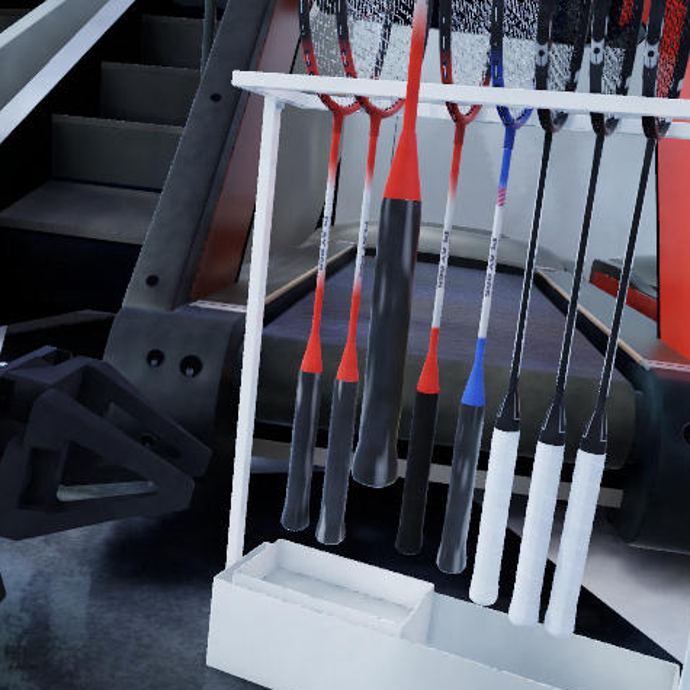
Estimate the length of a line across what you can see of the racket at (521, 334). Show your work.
Actual span: about 44.1 cm
Opposite edges: (483, 605), (553, 113)
Span in the image = sqrt((553 - 483)^2 + (605 - 113)^2) = 497 px
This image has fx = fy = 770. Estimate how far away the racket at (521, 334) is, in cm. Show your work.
Distance from the camera = focal length * actual span / span in the image = 770 * 44.1 / 497 = 68.3 cm
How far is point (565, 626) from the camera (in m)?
0.670
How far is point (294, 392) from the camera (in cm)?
108.4
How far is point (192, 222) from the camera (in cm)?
115.2
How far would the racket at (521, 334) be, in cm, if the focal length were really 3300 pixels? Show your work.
Distance from the camera = focal length * actual span / span in the image = 3300 * 44.1 / 497 = 292.8 cm
